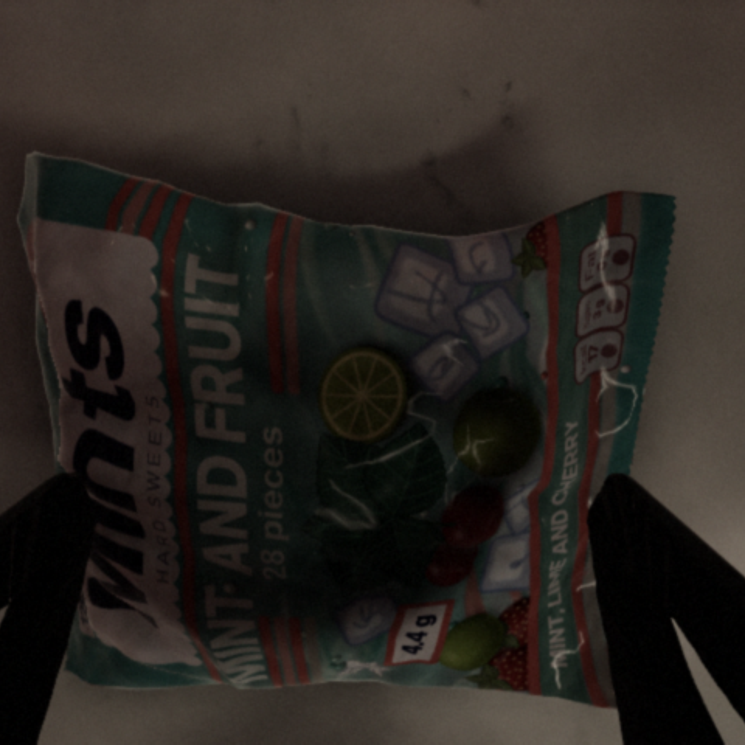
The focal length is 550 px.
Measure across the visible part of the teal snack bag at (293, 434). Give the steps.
Real size: about 13.5 cm
Endpoints: (51, 418), (631, 457)
Size in the image = sqrt((631 - 51)^2 + (457 - 418)^2) = 581 px
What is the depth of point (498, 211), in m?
0.15
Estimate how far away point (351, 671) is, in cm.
13.8
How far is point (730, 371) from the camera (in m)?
0.15
